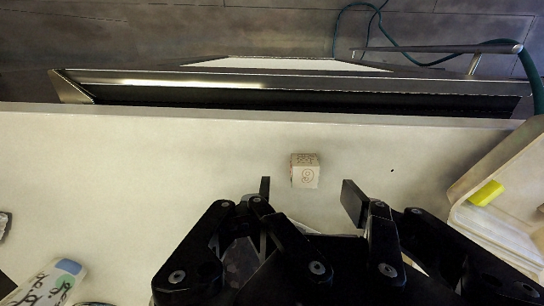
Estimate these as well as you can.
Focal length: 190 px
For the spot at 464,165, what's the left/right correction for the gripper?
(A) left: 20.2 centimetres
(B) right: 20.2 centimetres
(B)
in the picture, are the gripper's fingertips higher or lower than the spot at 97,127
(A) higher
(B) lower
(B)
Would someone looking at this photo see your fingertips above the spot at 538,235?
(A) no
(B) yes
(B)
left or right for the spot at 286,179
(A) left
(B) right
(A)
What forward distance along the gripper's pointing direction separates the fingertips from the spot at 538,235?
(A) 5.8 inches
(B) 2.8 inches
(B)
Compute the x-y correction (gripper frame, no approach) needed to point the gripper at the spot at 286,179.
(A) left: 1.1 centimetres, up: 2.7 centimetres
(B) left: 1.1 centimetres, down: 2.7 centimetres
(B)
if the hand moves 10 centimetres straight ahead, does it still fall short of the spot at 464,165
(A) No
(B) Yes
(A)
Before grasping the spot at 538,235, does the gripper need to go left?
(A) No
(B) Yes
(A)
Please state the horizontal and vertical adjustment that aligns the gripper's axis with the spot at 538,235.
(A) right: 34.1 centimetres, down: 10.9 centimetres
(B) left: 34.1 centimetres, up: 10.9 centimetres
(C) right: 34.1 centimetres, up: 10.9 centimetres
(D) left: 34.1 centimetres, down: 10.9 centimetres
(A)
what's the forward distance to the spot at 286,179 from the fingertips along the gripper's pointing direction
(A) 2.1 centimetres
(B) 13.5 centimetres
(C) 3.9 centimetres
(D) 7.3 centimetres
(D)
